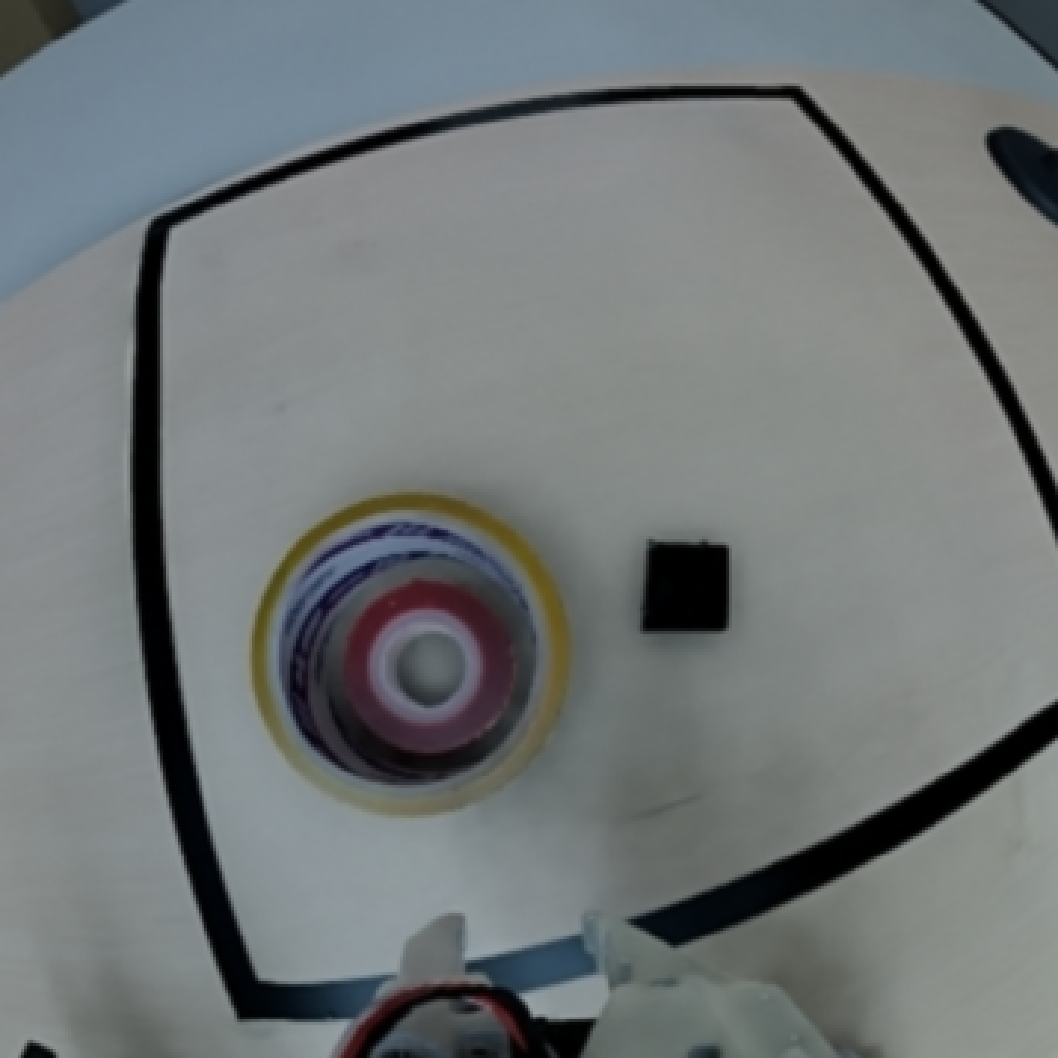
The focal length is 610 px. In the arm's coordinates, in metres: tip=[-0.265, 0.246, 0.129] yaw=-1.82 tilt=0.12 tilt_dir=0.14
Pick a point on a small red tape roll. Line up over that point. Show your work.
Small red tape roll: pixel (493, 677)
Spot straight below the gripper: (525, 874)
Gap right in the image ≈ -0.010 m
Gap up in the image ≈ 0.069 m
Image right, in the arm's axes = (cos(yaw), sin(yaw)) = (cos(-1.82), sin(-1.82)) = (-0.247, -0.969)
Image up, in the arm's axes = (-sin(yaw), cos(yaw)) = (0.969, -0.247)
Move = gap right · image right + gap up · image up = -0.010 · (-0.247, -0.969) + 0.069 · (0.969, -0.247) = (0.069, -0.007) m
Goal = tip + move = (-0.265, 0.246) + (0.069, -0.007) = (-0.196, 0.239) m
Length of the move = √(0.069² + (-0.007)²) = 0.069 m
Lined up already (within 0.02 m)? 0.069 ≥ 0.02, so no
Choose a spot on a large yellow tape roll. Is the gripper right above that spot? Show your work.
Large yellow tape roll: pixel (283, 623)
Spot straight below the gripper: (525, 874)
Gap right in the image ≈ -0.071 m
Gap up in the image ≈ 0.082 m
Image right, in the arm's axes = (cos(yaw), sin(yaw)) = (cos(-1.82), sin(-1.82)) = (-0.247, -0.969)
Image up, in the arm's axes = (-sin(yaw), cos(yaw)) = (0.969, -0.247)
Move = gap right · image right + gap up · image up = -0.071 · (-0.247, -0.969) + 0.082 · (0.969, -0.247) = (0.097, 0.049) m
Goal = tip + move = (-0.265, 0.246) + (0.097, 0.049) = (-0.168, 0.295) m
Length of the move = √(0.097² + 0.049²) = 0.109 m
Lined up (within 0.02 m)? 0.109 ≥ 0.02, so no
